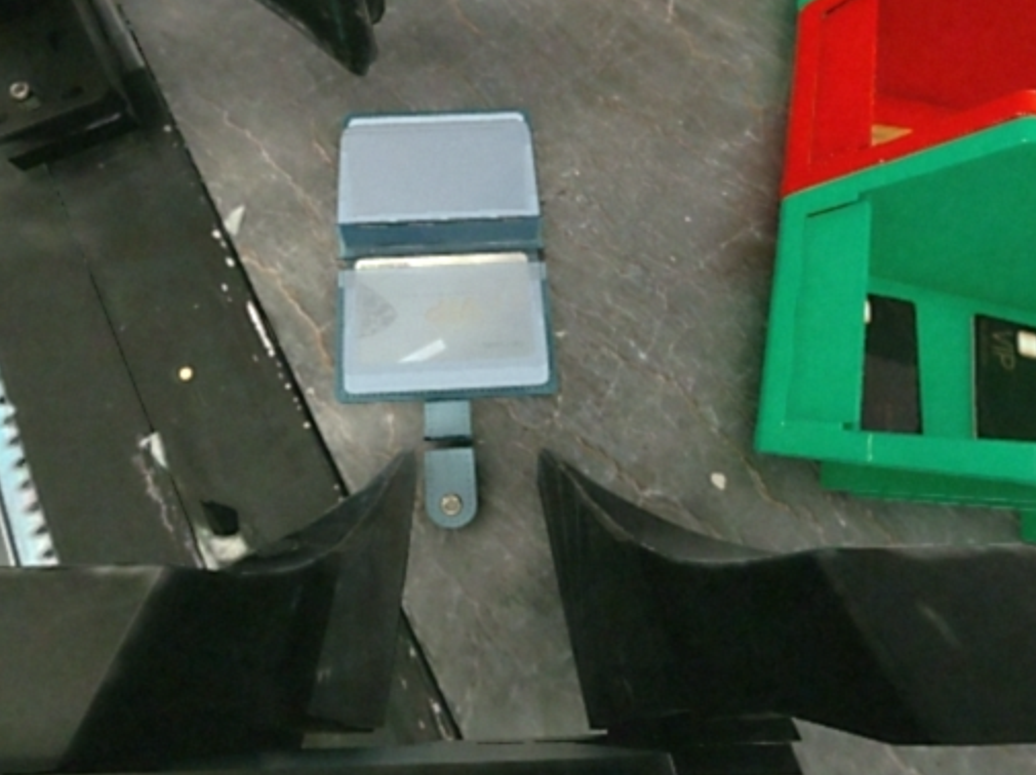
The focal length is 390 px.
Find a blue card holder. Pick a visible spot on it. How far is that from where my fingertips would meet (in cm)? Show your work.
Where the fingertips would meet: at (474, 448), depth: about 14.0 cm
Blue card holder: at (485, 327), depth: about 18.7 cm
Forward = object depth - fingertip depth = 18.7 - 14.0 = 4.7 cm
Right of the fingertips: about 0.5 cm
Down from the fingertips: about -5.0 cm
Straight-line distance = sqrt(forward^2 + right^2 + down^2) = sqrt(4.7^2 + 0.5^2 + (-5.0)^2) = 6.9 cm
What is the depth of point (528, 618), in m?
0.17
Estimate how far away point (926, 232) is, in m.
0.17
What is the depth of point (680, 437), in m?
0.18
